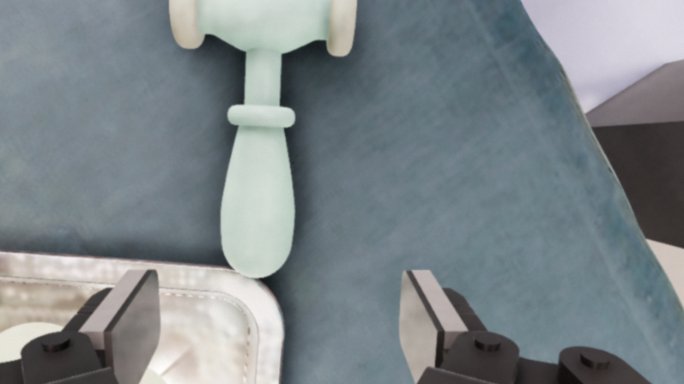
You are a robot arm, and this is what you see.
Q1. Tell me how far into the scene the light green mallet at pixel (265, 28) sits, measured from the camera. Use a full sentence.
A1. The light green mallet at pixel (265, 28) lies at roughly 20.3cm from the camera.

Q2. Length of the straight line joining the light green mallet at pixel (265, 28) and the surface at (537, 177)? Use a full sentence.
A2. In the real scene, the light green mallet at pixel (265, 28) and the surface at (537, 177) are separated by 13.4cm, point to point.

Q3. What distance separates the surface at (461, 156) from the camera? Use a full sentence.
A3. The surface at (461, 156) lies at roughly 24.6cm from the camera.

